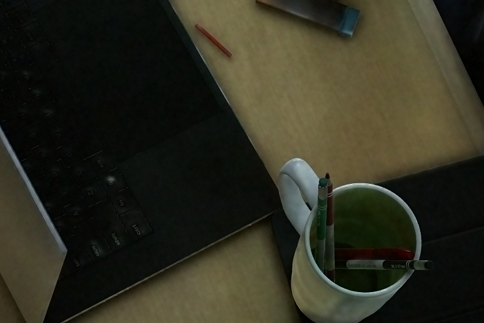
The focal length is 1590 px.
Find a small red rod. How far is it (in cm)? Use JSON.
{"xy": [228, 54], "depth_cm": 136.0}
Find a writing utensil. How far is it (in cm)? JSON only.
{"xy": [423, 266], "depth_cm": 111.8}
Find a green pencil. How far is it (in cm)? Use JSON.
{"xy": [320, 243], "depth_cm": 118.5}
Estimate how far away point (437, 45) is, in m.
1.38
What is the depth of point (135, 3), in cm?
135.6
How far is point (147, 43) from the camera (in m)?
1.35
